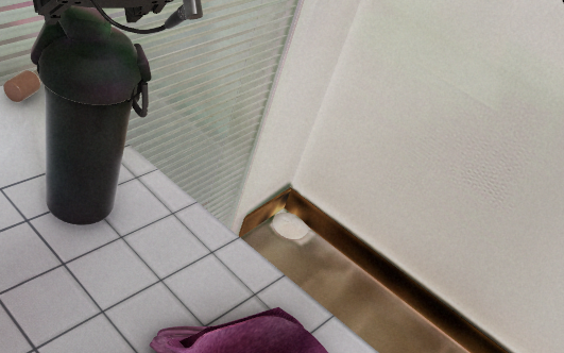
the small reddish-brown bottle at (19, 91)/the white oval disc at (290, 231) closer to camera: small reddish-brown bottle
the spot at pixel (110, 73) ↔ the white oval disc at (290, 231) distance (cm): 133.5
the black water bottle at (73, 154)-the spot at pixel (358, 319) closer to camera: black water bottle at (73, 154)
the spot at pixel (219, 250) depth (from camera) (cm): 67.6
estimated depth of the spot at pixel (22, 247) (cm): 60.7
point-to-point distance the small reddish-brown bottle at (19, 91)–the black water bottle at (73, 154) (cm): 22.8
the spot at pixel (490, 350) depth (cm): 164.6
the spot at pixel (244, 182) camera range (cm): 160.5
